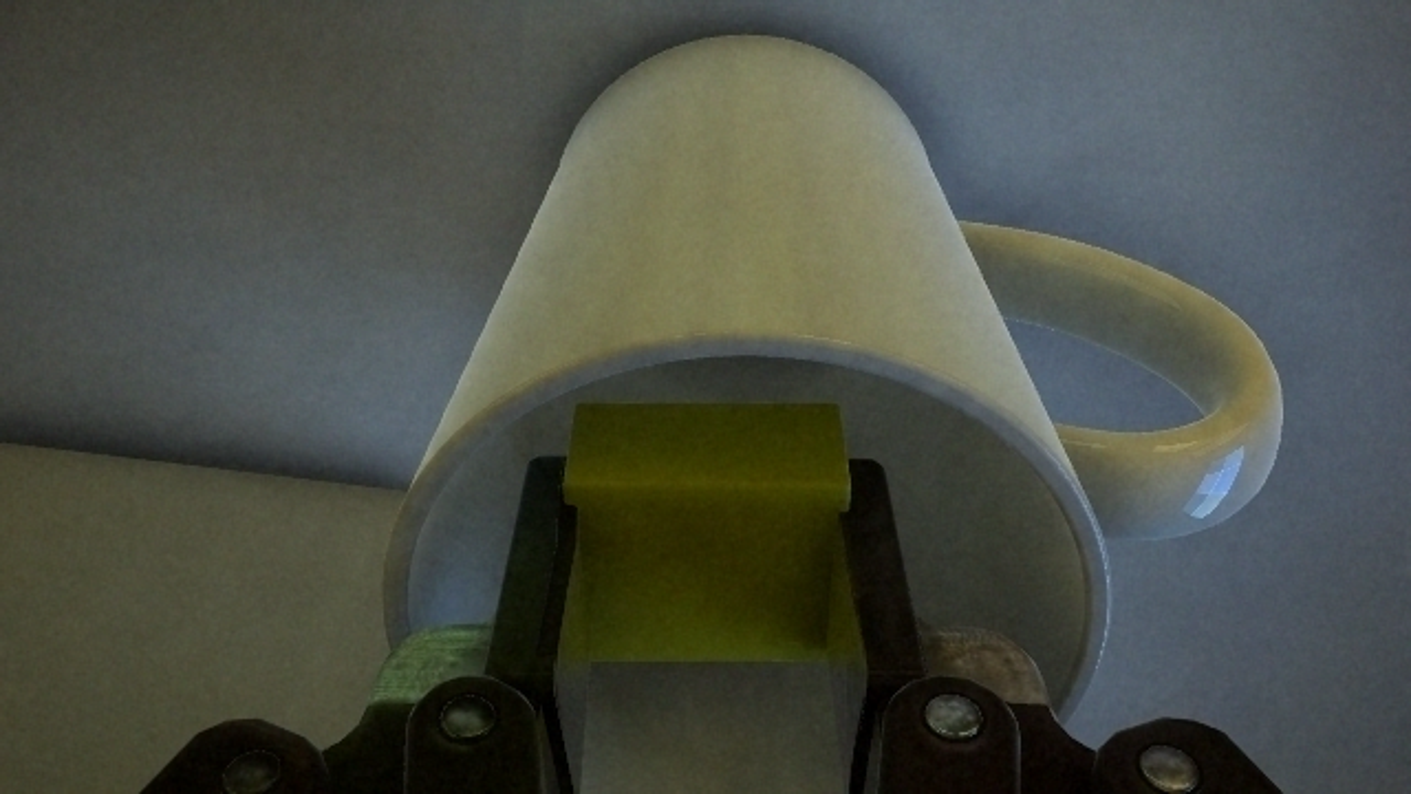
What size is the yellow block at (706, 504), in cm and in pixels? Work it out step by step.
Real span ~ 3.2 cm
Endpoints: (706, 404), (706, 661)
Span in pixels = 661 - 404 = 257 px
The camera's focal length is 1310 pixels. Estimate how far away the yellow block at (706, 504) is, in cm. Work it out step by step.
Depth = focal length * real span / span in pixels = 1310 * 3.2 / 257 = 16.3 cm
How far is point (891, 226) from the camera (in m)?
0.159
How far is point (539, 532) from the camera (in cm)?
14.4
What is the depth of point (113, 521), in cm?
25.1
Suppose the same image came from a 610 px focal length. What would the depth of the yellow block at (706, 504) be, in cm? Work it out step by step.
Depth = focal length * real span / span in pixels = 610 * 3.2 / 257 = 7.6 cm
